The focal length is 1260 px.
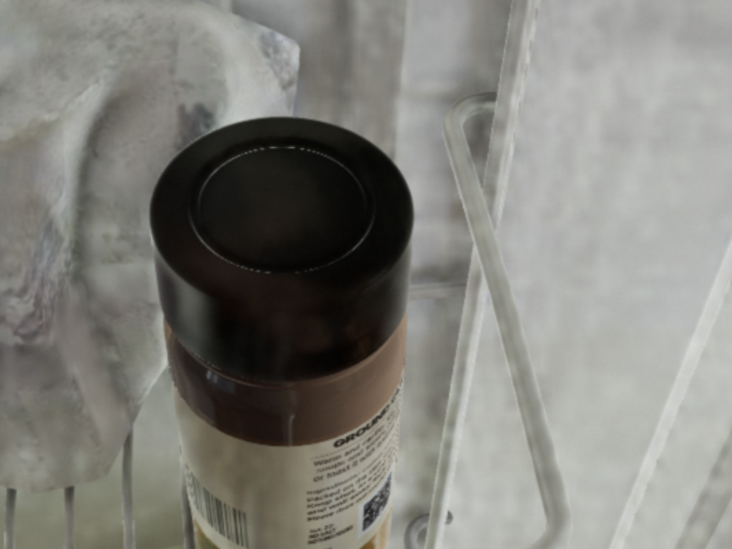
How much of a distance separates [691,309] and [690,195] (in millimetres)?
52

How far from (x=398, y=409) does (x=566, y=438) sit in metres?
0.191

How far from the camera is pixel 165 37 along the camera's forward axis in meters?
0.249

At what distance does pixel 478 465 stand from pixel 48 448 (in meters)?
0.185

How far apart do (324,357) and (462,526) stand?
10.39 inches

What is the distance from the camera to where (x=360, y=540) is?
254 millimetres

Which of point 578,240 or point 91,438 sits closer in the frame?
point 91,438

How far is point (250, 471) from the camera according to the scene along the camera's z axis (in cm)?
22.6

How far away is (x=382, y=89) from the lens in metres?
0.291

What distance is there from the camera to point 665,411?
418 mm

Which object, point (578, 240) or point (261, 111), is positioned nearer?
point (261, 111)

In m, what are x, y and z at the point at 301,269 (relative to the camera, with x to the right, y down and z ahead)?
(-0.010, -0.001, 0.197)

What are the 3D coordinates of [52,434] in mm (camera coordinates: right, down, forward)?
(-67, 34, 270)

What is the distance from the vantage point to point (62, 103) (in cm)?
23.8

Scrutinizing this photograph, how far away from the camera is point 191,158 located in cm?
21.2

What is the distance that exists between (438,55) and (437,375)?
0.123 m

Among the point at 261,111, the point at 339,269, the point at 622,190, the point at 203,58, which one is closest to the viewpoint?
the point at 339,269

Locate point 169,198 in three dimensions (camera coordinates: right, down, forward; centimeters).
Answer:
(-3.2, -1.2, 20.5)

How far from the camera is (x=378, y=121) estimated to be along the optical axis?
0.299 m

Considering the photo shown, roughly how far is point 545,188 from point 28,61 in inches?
5.36

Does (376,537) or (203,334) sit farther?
(376,537)

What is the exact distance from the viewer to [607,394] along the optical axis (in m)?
0.400

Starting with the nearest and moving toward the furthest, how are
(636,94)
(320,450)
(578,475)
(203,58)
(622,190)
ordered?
1. (320,450)
2. (203,58)
3. (636,94)
4. (622,190)
5. (578,475)
